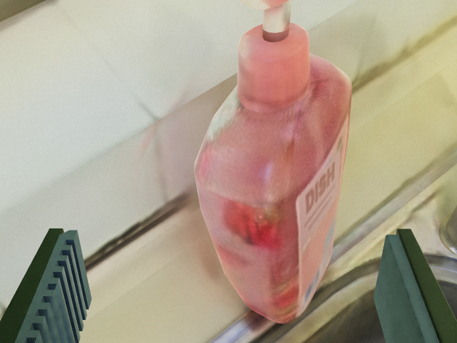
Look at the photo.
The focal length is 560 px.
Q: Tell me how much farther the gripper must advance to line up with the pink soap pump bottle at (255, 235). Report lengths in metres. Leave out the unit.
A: 0.129
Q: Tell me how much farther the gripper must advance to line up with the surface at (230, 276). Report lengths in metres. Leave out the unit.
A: 0.168
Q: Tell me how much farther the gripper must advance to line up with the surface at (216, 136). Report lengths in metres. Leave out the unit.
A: 0.143
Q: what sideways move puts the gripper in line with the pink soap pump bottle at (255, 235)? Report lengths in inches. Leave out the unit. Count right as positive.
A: 0.5
